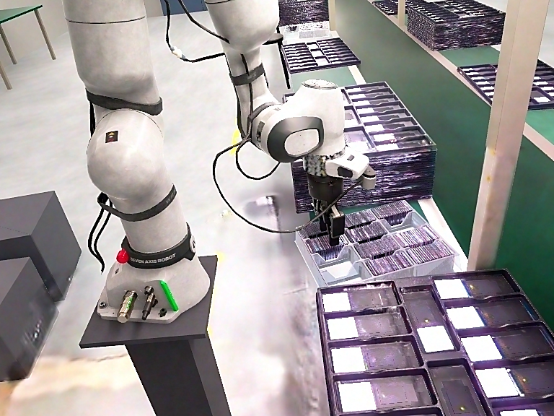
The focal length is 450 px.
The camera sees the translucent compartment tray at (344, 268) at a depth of 1015mm.
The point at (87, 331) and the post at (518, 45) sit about 876mm from each other.
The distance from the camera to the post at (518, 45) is 644mm.
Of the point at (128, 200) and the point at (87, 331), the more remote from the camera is the point at (87, 331).
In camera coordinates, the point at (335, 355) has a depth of 737mm.
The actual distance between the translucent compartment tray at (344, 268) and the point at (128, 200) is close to 522mm.
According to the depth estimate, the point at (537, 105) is 1657mm from the camera.
